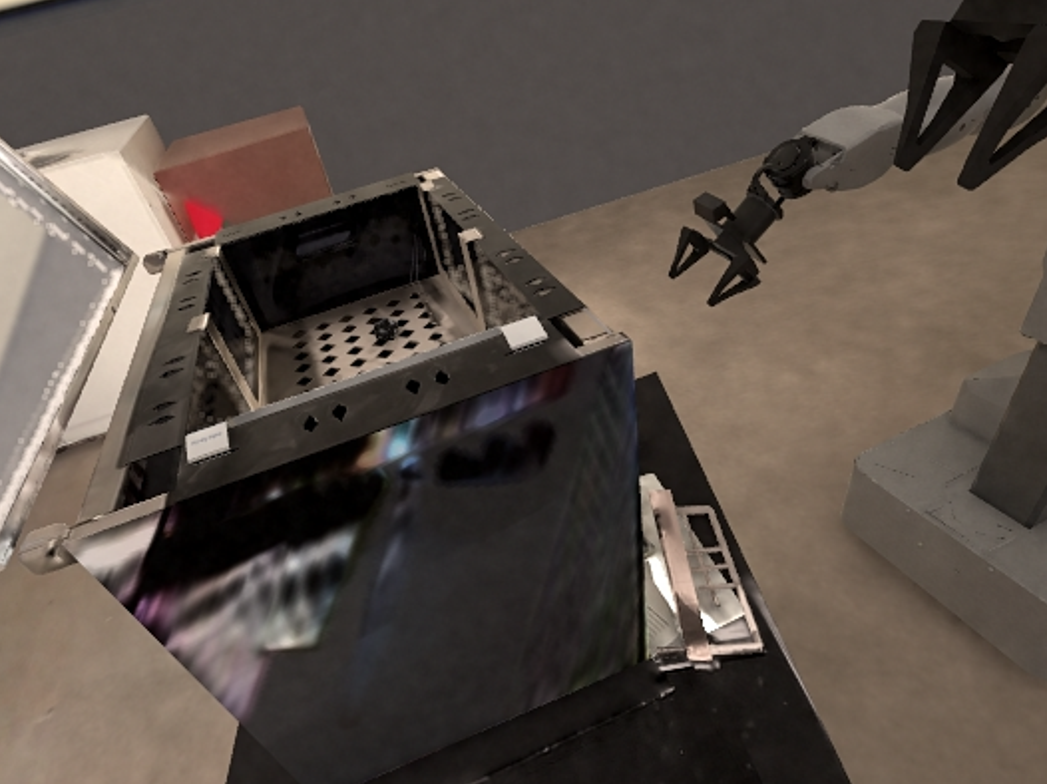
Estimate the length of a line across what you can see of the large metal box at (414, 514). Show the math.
Real span: about 56.0 cm
Endpoints: (151, 304), (614, 674)
Apparent span = sqrt((614 - 151)^2 + (674 - 304)^2) = 593 px
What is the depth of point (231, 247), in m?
0.687
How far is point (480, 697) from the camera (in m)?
0.550
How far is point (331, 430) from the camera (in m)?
0.357
